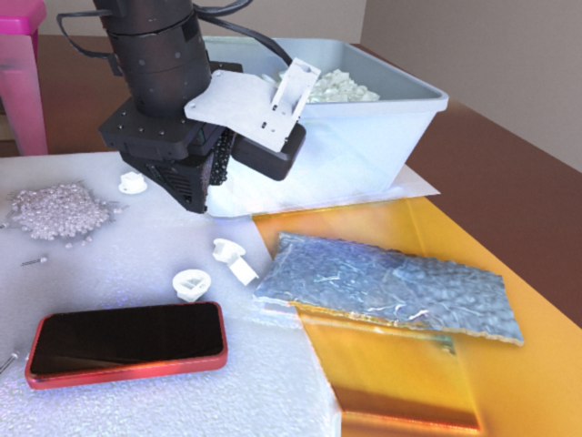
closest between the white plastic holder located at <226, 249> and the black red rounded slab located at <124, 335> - The black red rounded slab.
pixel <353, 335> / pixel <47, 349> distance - 9.2 inches.
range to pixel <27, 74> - 47.9 inches.
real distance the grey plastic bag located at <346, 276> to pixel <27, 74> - 46.2 inches.
